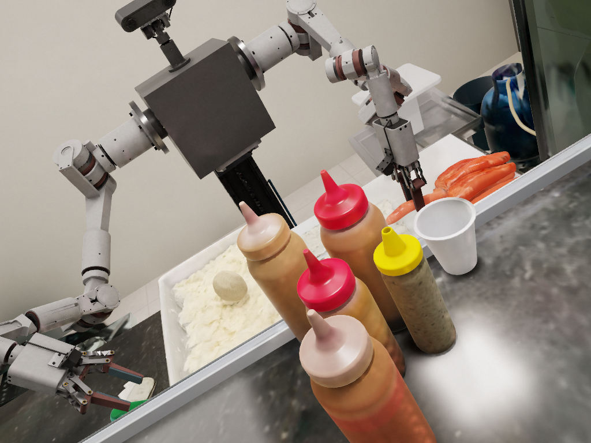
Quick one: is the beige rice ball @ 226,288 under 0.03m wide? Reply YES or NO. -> NO
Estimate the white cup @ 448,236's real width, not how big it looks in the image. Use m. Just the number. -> 0.066
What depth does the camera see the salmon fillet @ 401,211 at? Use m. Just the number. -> 1.032
